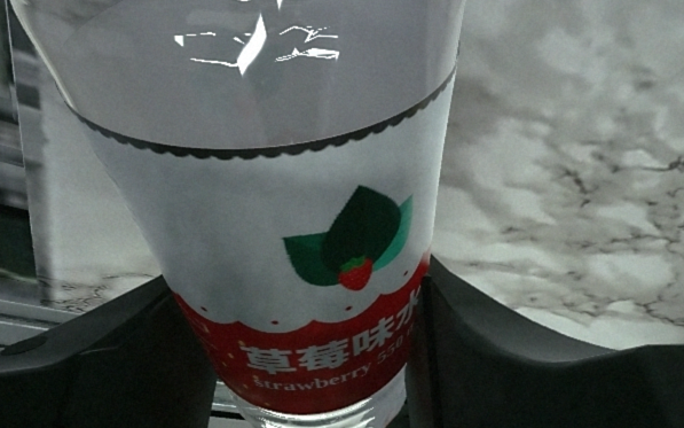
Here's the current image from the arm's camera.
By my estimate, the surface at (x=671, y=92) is 5in from the camera.
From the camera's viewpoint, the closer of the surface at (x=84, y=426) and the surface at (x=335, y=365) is the surface at (x=84, y=426).
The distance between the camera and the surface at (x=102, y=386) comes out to 3in.
